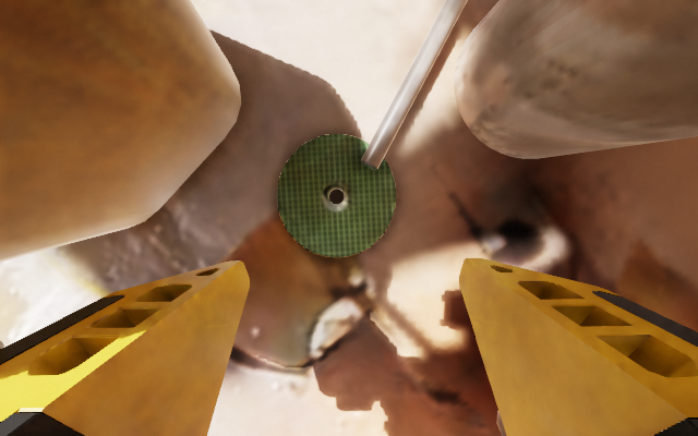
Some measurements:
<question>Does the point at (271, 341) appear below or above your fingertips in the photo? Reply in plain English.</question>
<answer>The point at (271, 341) appears below the fingertips in the photo.</answer>
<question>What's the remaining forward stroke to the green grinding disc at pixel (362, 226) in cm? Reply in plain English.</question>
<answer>Roughly 5.1 cm.</answer>
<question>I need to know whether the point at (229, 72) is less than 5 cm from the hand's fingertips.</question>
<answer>no</answer>
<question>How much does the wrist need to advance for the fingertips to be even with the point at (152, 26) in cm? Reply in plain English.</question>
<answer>Approx. 1.5 cm.</answer>
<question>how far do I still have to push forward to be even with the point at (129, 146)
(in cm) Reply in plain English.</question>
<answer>Something like 1.8 cm.</answer>
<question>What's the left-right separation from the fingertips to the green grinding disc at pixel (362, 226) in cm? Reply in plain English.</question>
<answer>About 0.7 cm right.</answer>
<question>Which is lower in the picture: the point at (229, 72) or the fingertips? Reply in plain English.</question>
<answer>In the picture, the fingertips appear lower than the point at (229, 72).</answer>
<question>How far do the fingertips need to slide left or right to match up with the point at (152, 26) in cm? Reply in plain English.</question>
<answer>Roughly 5.6 cm left.</answer>
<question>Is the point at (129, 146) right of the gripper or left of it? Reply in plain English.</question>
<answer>Left, judging by the image.</answer>
